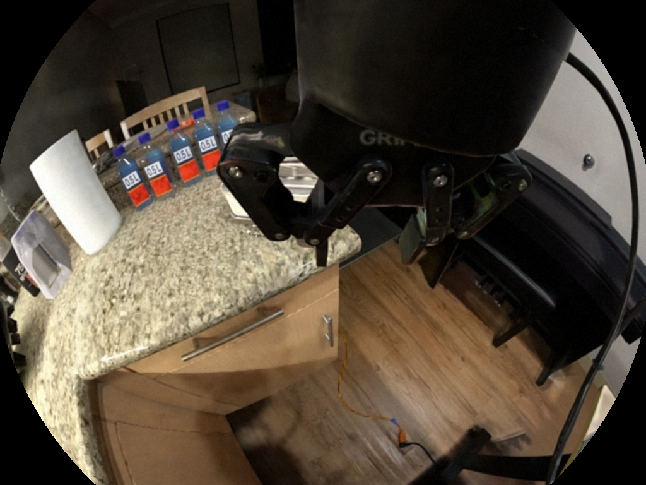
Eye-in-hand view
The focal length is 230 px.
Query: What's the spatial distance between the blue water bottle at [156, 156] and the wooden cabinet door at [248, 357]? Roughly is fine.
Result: 52 centimeters
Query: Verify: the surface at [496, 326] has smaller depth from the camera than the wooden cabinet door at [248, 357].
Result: No
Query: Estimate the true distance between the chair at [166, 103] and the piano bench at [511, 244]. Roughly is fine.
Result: 175 centimeters
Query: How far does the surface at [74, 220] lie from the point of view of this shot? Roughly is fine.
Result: 30 centimeters
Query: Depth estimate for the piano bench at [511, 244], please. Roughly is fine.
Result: 78 centimeters
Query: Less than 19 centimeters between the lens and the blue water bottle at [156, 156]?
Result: No
